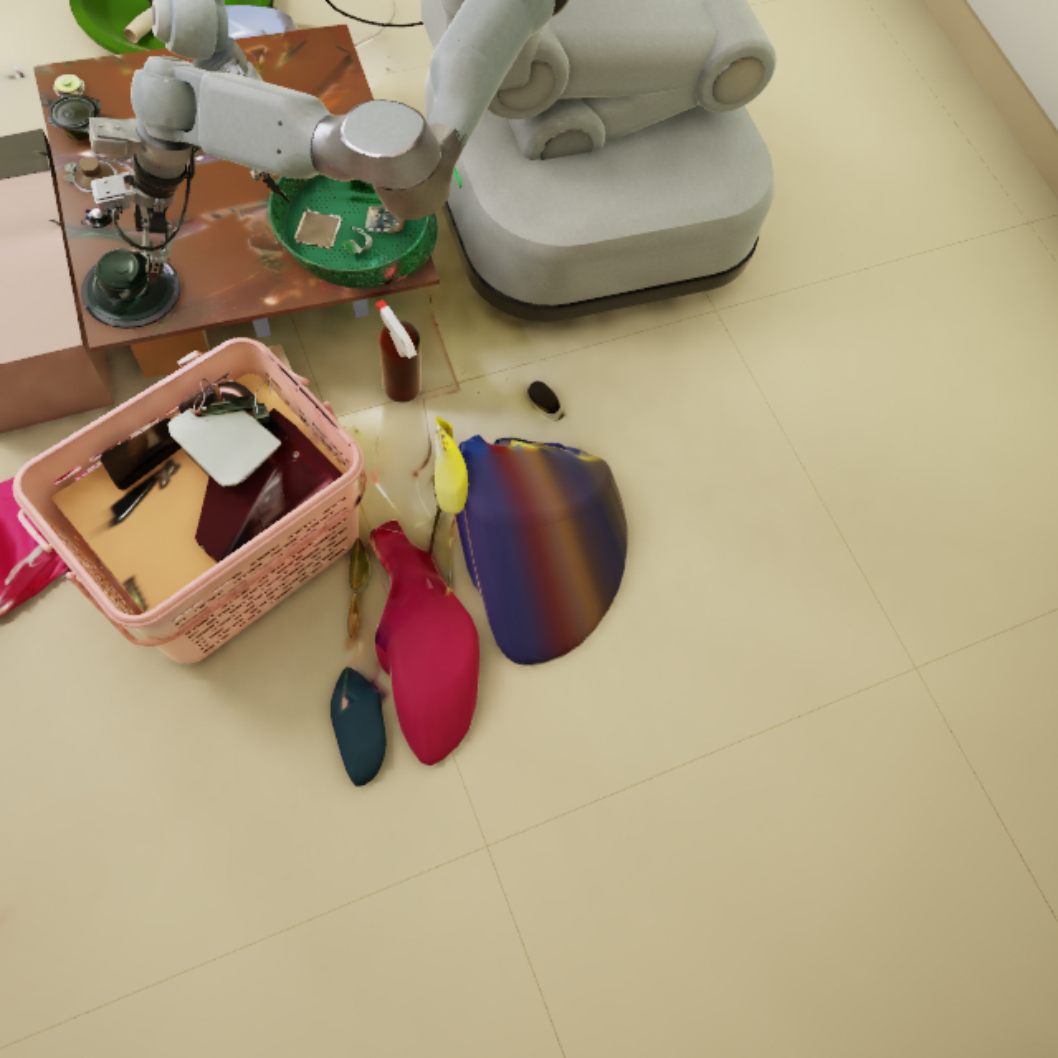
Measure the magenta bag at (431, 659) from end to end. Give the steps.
Real span ~ 39.6 cm
Edges: (387, 522), (459, 743)
Span in the image = sqrt((459 - 387)**2 + (743 - 522)**2) = 232 px
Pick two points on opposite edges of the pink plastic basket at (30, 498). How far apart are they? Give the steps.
Real span ~ 43.9 cm
Edges: (77, 588), (328, 403)
Span in the image = sqrt((328 - 77)**2 + (588 - 403)**2) = 312 px
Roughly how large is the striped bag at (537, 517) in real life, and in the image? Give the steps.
Real span ~ 39.2 cm
Edges: (505, 438), (586, 637)
Span in the image = sqrt((586 - 505)**2 + (637 - 438)**2) = 215 px
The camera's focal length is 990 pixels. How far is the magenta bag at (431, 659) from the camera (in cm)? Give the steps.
Depth = focal length * real span / span in the image = 990 * 39.6 / 232 = 169.0 cm
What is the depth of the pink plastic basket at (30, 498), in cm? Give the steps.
Depth = focal length * real span / span in the image = 990 * 43.9 / 312 = 139.3 cm
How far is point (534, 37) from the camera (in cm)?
151.8
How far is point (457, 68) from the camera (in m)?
1.177
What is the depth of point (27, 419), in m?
1.692
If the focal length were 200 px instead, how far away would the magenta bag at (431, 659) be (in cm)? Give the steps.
Depth = focal length * real span / span in the image = 200 * 39.6 / 232 = 34.1 cm
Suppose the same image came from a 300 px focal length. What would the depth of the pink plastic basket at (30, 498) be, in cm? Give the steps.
Depth = focal length * real span / span in the image = 300 * 43.9 / 312 = 42.2 cm
